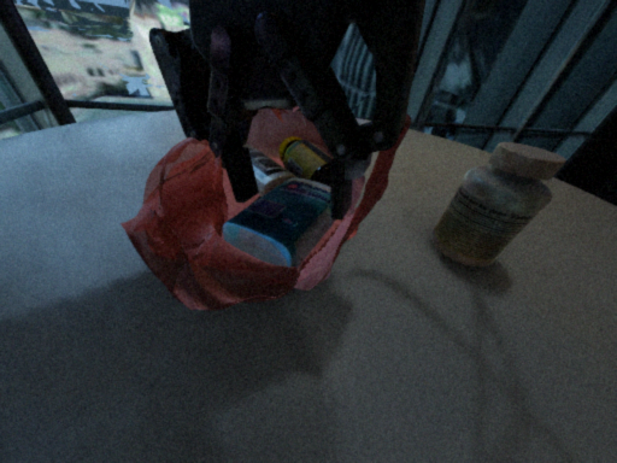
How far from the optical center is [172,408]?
9.9 cm

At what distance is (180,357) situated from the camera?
0.115m

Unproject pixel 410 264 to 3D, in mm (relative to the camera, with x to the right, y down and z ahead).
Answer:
(88, 29, 186)

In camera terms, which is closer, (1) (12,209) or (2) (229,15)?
(2) (229,15)

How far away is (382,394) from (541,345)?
0.118m

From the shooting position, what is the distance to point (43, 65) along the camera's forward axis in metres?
0.818

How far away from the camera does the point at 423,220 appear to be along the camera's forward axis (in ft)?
0.800

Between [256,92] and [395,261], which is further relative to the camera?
[395,261]

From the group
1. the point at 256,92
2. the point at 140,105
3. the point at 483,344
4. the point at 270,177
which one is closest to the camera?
the point at 256,92

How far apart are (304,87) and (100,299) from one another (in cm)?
17.2

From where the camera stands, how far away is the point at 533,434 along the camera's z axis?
10.4 cm

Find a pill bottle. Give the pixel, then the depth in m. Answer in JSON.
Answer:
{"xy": [510, 204], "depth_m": 0.151}

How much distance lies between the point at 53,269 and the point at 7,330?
0.044 m

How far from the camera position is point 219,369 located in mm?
113

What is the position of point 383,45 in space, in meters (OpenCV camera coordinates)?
(0.028, -0.070, 0.080)

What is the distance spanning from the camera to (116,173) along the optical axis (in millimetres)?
259

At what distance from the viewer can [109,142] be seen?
32.6 cm

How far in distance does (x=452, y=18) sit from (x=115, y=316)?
1745mm
